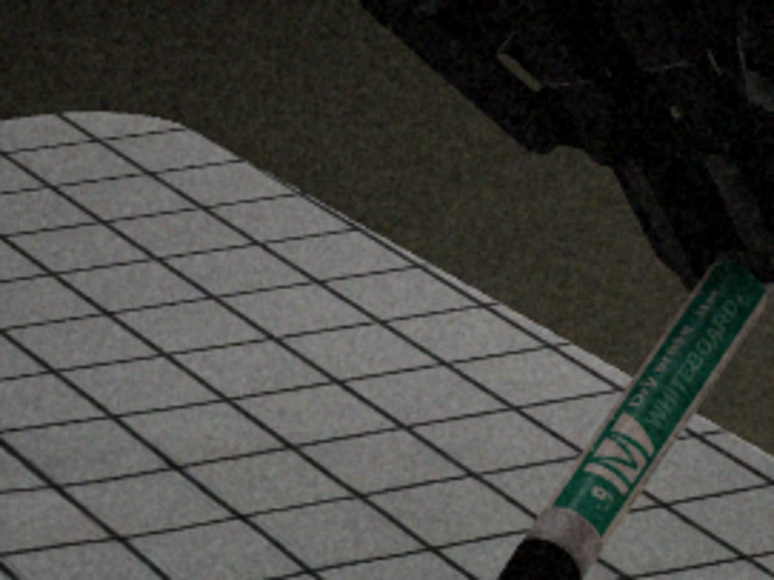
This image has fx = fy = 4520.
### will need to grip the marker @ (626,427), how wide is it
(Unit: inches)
0.6 inches

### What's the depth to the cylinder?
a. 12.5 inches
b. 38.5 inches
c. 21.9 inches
b. 38.5 inches

